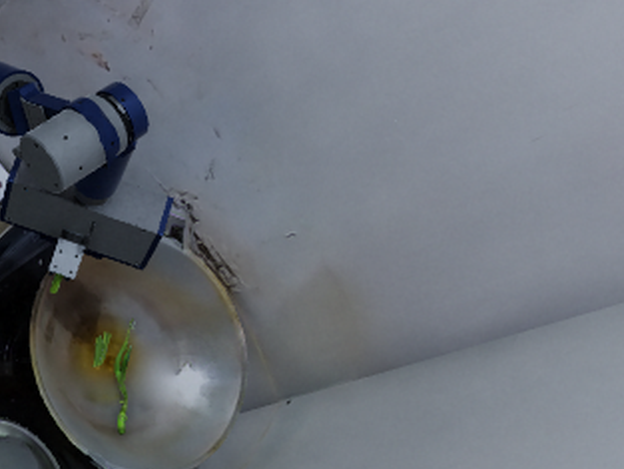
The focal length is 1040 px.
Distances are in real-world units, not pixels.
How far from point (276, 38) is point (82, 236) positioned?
0.28m

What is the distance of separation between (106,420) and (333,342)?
0.964ft

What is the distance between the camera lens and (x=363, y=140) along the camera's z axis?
1093 mm

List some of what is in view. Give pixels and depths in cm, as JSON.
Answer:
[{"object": "metal wok", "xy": [166, 362], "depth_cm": 130.1}]

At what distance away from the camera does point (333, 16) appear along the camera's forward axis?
102.3cm

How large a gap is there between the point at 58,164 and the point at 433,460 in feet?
1.57

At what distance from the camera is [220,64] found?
1123 mm

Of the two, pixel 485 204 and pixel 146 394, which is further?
pixel 146 394

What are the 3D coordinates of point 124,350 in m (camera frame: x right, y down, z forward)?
(-0.232, 0.144, 1.273)

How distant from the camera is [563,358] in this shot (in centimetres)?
104.5

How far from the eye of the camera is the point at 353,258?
119.6cm

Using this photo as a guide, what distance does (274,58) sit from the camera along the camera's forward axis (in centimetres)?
108.5

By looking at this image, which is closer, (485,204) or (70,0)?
(485,204)

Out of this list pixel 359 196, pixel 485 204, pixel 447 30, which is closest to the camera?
pixel 447 30

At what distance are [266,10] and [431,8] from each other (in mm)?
175

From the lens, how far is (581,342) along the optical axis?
3.444 feet

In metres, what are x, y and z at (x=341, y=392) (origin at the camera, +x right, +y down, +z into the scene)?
(0.035, 0.197, 1.313)

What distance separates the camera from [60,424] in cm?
110.6
